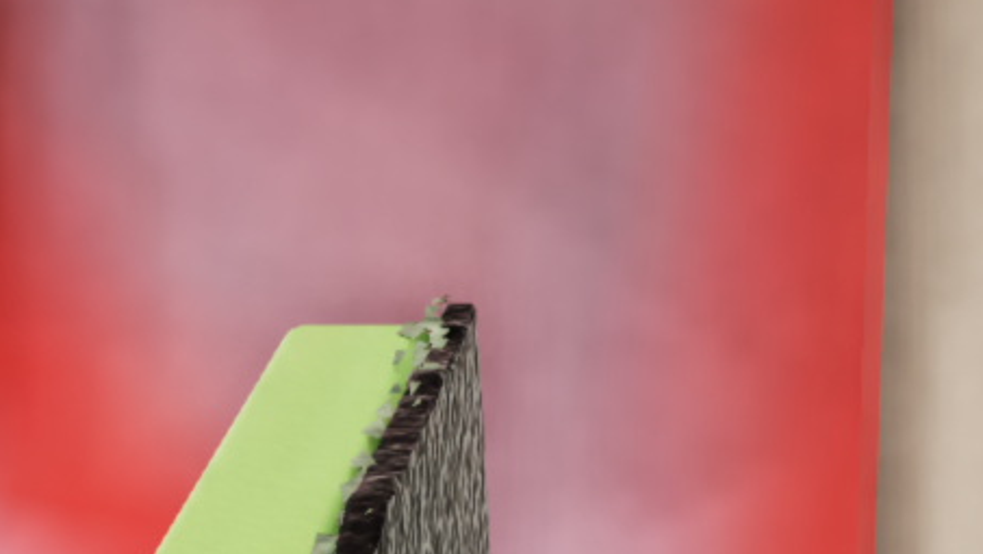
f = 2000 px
Question: where's the point at (103, 109) from the tool tip, lateral vertical and depth
Answer in centimetres. Number only. Positive means right and down and forward.
Answer: (-3.8, -1.6, +1.5)

Question: Does reaching the point at (511, 463) mean moving the hand left or right?
Answer: left

Question: How far forward, along the gripper's axis, is the point at (511, 463) from the tips of the jaws in centimetres? Number only.
Answer: 1.4

